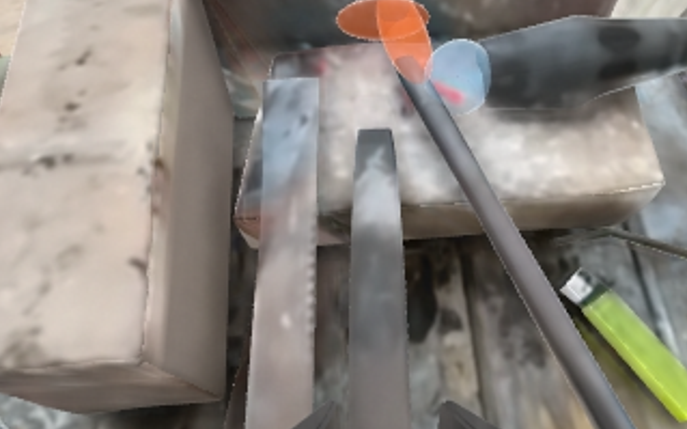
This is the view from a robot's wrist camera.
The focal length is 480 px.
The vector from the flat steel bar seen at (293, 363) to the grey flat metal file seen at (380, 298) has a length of four centimetres.
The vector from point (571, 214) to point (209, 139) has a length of eighteen centimetres.
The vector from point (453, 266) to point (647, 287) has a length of ten centimetres.
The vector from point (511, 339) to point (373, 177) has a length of eleven centimetres.
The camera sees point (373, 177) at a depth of twenty centimetres.
